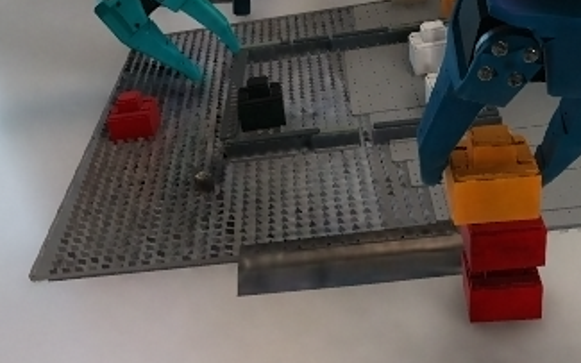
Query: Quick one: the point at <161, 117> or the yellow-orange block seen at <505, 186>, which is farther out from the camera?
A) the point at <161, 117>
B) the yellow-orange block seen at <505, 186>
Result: A) the point at <161, 117>
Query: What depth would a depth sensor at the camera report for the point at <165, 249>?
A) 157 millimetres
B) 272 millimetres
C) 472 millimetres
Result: C) 472 millimetres
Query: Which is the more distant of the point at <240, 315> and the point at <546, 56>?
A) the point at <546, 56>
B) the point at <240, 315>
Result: B) the point at <240, 315>
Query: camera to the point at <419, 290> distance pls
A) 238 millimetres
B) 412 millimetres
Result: B) 412 millimetres
